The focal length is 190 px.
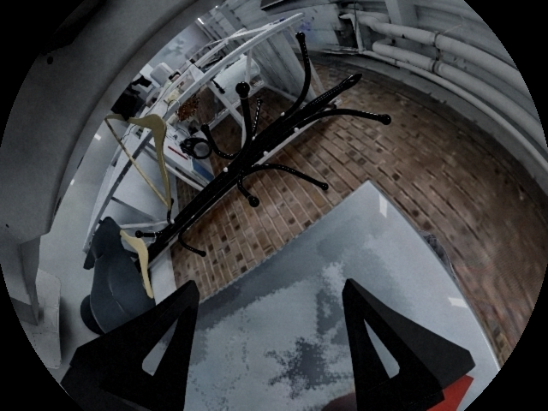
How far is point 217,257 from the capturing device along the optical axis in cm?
111.3

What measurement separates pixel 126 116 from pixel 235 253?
2.838 feet

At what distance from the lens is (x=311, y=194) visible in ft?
3.18

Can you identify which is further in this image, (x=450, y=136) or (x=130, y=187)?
(x=130, y=187)

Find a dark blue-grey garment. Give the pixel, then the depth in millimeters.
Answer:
(120, 291), 517 millimeters

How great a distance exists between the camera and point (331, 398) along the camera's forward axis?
0.389 ft

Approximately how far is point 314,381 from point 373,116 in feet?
1.40

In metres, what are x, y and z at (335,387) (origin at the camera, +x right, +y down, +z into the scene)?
(0.061, 0.182, 0.124)

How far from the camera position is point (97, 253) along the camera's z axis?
568 mm

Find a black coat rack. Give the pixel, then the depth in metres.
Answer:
(262, 142), 0.444 metres

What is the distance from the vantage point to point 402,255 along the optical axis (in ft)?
0.50

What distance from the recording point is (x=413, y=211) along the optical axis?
677 mm

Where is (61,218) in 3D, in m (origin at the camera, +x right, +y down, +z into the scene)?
(-1.623, 0.101, 0.816)

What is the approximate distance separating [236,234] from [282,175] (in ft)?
1.44

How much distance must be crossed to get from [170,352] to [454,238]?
917 millimetres

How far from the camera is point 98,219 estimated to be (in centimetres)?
83.6

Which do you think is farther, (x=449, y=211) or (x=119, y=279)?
(x=449, y=211)

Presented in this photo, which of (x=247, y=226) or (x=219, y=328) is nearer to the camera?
(x=219, y=328)

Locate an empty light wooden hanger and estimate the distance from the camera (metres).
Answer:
(156,121), 0.447 metres

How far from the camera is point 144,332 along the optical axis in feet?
0.16
